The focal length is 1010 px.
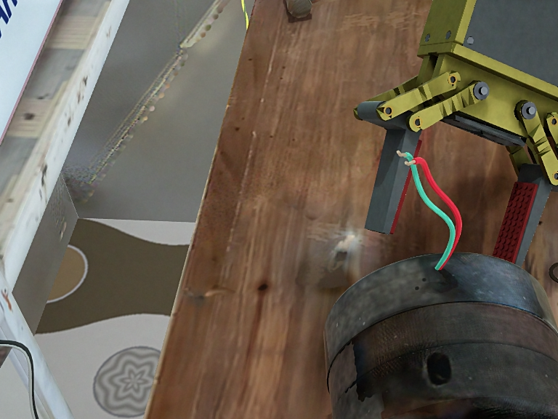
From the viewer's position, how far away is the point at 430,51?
0.58 meters

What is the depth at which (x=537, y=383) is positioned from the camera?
480 mm

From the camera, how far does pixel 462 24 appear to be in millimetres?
565

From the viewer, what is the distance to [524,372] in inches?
18.94

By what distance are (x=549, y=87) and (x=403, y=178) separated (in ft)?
0.35

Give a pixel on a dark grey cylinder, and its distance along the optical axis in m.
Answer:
[466,284], 0.512 m

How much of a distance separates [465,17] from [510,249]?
0.466 feet

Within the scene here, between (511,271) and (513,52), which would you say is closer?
(511,271)

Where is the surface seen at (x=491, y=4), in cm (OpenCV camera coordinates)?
(12.1, -11.6, 57.1)

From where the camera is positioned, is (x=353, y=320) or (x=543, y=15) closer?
(x=353, y=320)

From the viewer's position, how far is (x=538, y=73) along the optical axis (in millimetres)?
587

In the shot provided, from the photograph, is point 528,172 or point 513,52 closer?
point 513,52

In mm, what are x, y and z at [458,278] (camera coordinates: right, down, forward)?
(92, 35, 514)

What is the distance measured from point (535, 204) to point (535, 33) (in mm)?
101

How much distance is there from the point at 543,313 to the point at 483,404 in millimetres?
80

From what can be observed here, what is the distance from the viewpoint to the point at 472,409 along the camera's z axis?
46.8 centimetres

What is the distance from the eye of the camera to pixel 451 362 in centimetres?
48.1

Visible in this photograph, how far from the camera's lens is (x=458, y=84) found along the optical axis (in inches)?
22.72
